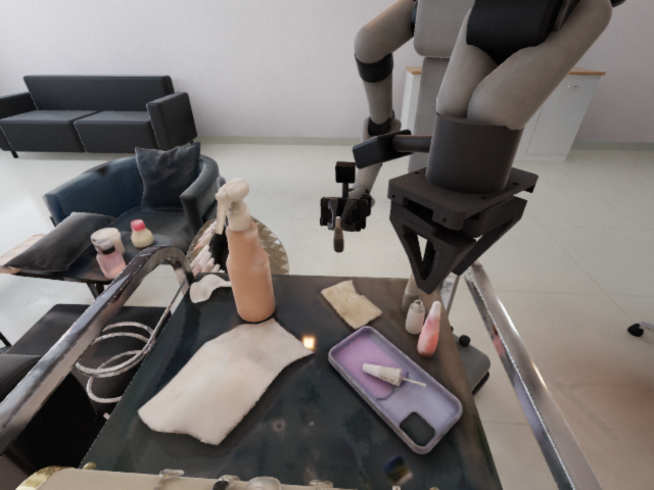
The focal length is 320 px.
A straight line from the pink bottle seen at x=114, y=262 to the white paper towel seen at x=245, y=378 would be 80.4 cm long.
The black cushion seen at x=171, y=180 is at a depth of 158.2 cm.
The range from the camera to the peach spray bottle seen at x=242, y=244 is 39.7 cm.
In camera coordinates, the white paper towel seen at x=245, y=378 has a depth of 37.2 cm.
The estimated distance from the dark cushion seen at x=62, y=253 to the peach spray bottle seen at x=242, y=244 is 90.0 cm.
Checking the dark cushion seen at x=62, y=253 against the white paper wipe seen at x=199, y=294, the one with less depth is the white paper wipe.
Looking through the camera, the pink bottle seen at x=114, y=262 is about 96.0 cm away.
